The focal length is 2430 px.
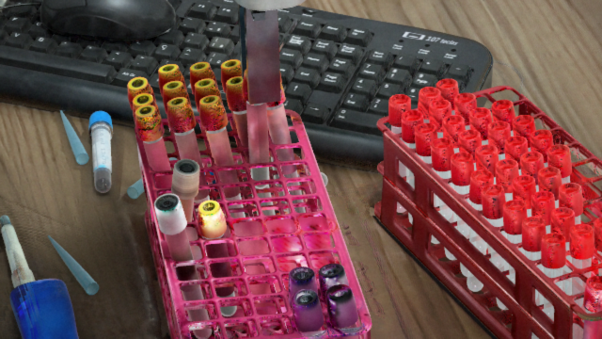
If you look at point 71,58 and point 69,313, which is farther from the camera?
point 71,58

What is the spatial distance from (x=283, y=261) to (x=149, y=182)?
0.096 meters

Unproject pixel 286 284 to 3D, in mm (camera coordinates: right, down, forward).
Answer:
(-9, 70, 1483)

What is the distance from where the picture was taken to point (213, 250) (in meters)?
1.442

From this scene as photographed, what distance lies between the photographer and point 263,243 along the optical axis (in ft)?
4.803

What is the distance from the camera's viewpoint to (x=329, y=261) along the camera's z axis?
1473 millimetres

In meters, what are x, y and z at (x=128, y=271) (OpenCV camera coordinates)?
(-0.109, 0.064, 1.527)

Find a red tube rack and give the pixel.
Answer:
(506,293)

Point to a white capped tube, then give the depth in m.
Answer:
(182, 254), 1.410 m

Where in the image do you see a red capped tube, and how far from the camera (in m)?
(557, 250), 1.404 m

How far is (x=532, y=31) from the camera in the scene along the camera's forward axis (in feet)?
5.891

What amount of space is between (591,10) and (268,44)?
0.446 m

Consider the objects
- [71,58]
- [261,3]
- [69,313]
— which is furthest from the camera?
[71,58]

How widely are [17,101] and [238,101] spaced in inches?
9.54

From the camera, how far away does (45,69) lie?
169.4 cm

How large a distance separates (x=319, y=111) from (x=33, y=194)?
0.663 feet

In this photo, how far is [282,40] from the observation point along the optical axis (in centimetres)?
172.4

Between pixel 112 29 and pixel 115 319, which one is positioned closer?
pixel 115 319

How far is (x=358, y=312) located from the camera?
1.374m

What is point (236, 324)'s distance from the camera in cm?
141.7
